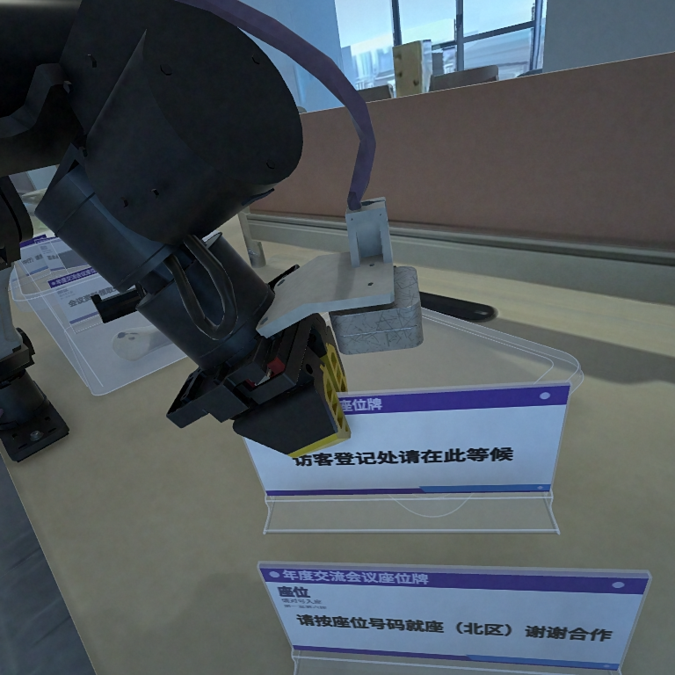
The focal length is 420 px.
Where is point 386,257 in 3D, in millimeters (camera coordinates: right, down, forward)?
(24, -39, 206)

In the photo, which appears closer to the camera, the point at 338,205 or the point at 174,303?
the point at 174,303

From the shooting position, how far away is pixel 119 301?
585 millimetres

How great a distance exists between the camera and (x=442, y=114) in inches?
22.06

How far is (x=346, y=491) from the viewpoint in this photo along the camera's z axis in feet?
1.015

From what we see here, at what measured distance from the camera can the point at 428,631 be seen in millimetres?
257

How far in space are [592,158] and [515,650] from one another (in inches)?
18.54

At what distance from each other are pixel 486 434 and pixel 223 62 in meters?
0.234

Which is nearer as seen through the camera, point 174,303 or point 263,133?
point 263,133

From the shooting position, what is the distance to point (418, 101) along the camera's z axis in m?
0.575

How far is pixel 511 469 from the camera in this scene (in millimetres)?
280

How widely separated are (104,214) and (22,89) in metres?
0.054

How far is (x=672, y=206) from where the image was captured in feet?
1.430

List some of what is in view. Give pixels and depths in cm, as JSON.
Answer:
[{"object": "clear name plate holder", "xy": [378, 477], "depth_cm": 29.7}]

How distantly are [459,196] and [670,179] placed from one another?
0.781 feet

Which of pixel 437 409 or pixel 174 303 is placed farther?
pixel 437 409

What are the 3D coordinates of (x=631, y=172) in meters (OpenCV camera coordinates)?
(0.309, -0.173, 0.447)

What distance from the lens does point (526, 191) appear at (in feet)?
1.738
